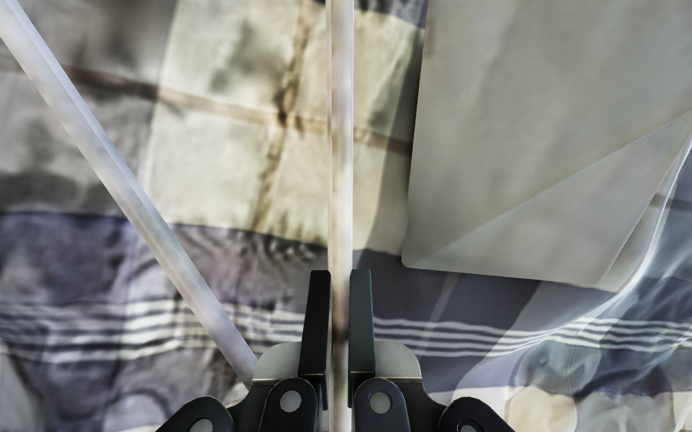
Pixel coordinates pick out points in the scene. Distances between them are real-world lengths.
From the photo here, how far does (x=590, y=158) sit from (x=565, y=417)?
306mm

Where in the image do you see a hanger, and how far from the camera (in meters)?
(109,159), 0.089 meters

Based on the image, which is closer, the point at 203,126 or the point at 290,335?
the point at 203,126

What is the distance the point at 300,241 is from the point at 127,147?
12.3 centimetres

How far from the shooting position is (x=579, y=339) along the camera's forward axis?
1.190 ft

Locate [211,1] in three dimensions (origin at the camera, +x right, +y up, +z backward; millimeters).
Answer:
(-86, 138, -203)

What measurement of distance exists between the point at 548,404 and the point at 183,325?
379 millimetres

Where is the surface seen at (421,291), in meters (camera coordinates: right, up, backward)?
(0.060, -0.059, -0.251)

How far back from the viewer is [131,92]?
0.192m

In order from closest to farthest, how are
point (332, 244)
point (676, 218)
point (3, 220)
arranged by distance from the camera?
point (332, 244), point (3, 220), point (676, 218)

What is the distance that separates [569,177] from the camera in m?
0.197

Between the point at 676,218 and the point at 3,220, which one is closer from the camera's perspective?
the point at 3,220

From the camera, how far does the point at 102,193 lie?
191 mm

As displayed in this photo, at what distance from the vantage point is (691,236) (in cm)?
32.5

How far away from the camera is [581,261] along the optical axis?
243 mm

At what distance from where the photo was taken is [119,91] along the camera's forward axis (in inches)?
7.42

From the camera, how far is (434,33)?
21.4 centimetres

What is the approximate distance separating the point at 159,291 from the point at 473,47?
26.6 centimetres
